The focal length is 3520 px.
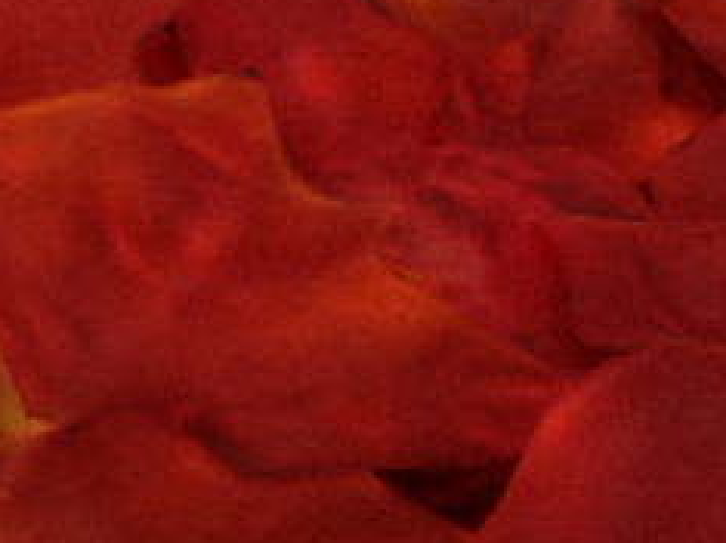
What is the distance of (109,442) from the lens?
34.0 centimetres

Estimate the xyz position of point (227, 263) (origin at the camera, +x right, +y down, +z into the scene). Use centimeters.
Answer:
(-1.5, -0.1, 38.1)

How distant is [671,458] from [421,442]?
3.0 centimetres

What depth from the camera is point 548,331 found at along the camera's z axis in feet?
1.45

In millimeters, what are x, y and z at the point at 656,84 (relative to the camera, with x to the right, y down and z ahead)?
(42, -27, 506)

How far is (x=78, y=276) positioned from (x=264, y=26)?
0.11 m

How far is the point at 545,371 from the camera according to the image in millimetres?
375

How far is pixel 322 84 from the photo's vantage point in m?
0.46

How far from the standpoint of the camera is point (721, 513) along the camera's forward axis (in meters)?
0.33

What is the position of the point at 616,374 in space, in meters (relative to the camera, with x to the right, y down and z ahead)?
(0.025, 0.010, 0.345)

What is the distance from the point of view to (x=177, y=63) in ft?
1.51

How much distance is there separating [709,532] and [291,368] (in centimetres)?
4.9

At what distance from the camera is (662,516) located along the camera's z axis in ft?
1.09

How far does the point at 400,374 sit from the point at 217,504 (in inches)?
1.29

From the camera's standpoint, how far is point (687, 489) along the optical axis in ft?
1.10

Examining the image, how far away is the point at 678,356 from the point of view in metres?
0.35
